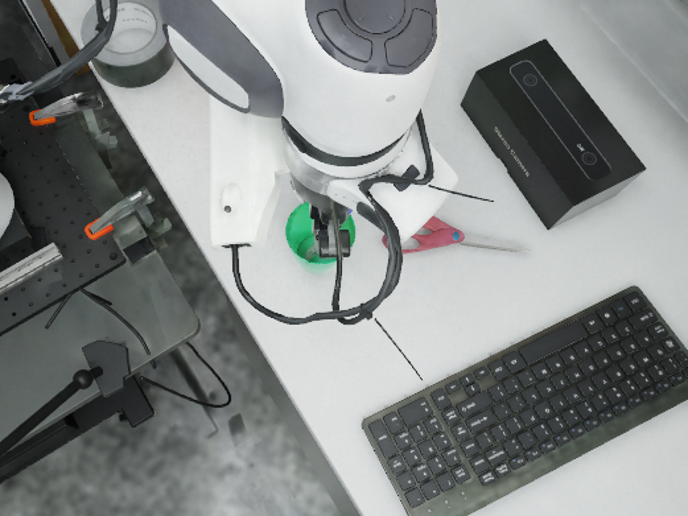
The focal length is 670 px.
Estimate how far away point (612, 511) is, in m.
0.71
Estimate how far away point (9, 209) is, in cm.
89.7
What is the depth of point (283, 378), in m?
0.76
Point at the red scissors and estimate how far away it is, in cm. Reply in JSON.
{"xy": [440, 232], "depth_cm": 80.5}
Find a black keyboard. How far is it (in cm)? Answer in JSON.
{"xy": [608, 391], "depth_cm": 73.1}
